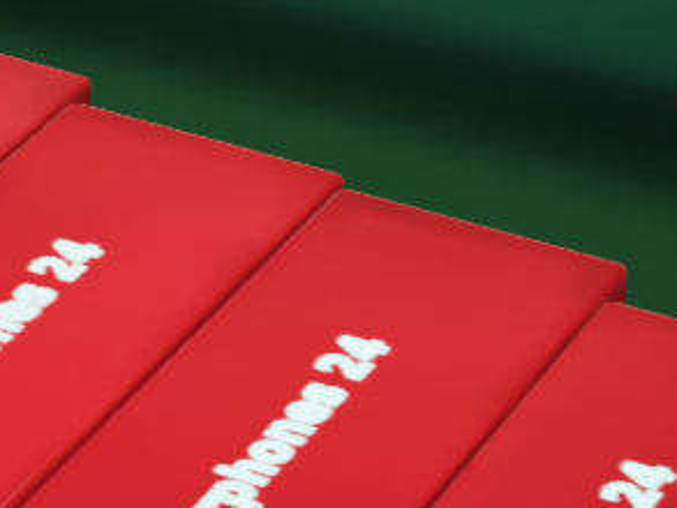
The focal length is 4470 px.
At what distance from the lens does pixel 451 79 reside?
1.04m

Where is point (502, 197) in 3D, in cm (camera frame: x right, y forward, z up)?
(3.6, 99.0, 1.3)

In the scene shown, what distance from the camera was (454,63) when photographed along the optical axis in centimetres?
104.5

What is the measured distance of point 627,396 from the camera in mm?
533

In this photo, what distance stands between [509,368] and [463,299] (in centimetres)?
1.7

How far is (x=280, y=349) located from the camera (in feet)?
1.76

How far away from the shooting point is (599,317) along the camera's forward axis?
1.802 feet

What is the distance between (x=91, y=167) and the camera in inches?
22.63

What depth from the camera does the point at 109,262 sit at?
1.818 ft

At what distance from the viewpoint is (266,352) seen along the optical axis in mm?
537

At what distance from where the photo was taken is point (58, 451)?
51.6 cm

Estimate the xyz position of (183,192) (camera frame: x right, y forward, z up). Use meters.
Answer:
(-0.020, 0.570, 0.008)

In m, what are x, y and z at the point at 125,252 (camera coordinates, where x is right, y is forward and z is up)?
(-0.026, 0.556, 0.000)
